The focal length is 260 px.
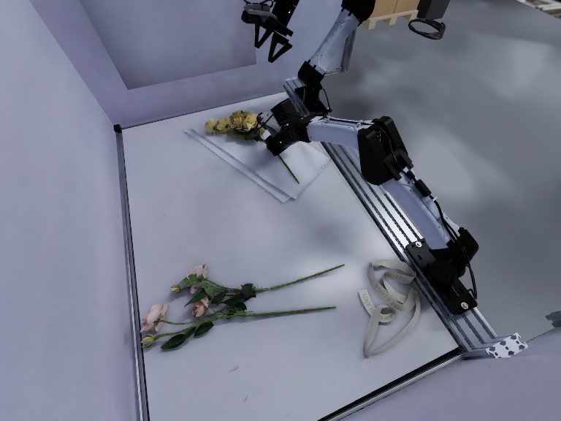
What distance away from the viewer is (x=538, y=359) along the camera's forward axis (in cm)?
41.3

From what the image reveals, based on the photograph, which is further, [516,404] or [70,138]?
[70,138]

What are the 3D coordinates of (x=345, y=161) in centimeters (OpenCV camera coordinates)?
(23.1, -17.6, 91.9)

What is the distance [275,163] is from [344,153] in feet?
0.85

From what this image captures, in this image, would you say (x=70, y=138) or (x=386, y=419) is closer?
(x=386, y=419)

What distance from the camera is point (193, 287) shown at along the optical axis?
2.166 feet

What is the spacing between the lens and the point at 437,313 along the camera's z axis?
66.0 centimetres

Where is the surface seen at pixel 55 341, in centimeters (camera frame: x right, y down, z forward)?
(-35.5, 20.7, 40.5)

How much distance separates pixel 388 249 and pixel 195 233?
57.3 centimetres

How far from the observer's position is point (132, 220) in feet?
2.63

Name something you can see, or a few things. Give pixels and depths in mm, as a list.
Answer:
- pale pink flowers (200, 305): 633 mm
- white wrapping paper (257, 156): 943 mm
- cream ribbon (369, 333): 622 mm
- single pale pink rose (153, 321): 596 mm
- yellow flowers (239, 118): 979 mm

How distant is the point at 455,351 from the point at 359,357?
0.826ft

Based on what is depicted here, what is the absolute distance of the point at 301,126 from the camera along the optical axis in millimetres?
699

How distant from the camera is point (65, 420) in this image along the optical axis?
0.38 metres

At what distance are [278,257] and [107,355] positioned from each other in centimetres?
43.7

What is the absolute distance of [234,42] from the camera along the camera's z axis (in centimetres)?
94.1

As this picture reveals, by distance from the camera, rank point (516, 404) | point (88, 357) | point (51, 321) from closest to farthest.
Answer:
point (516, 404), point (51, 321), point (88, 357)

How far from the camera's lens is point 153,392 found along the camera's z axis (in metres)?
0.57
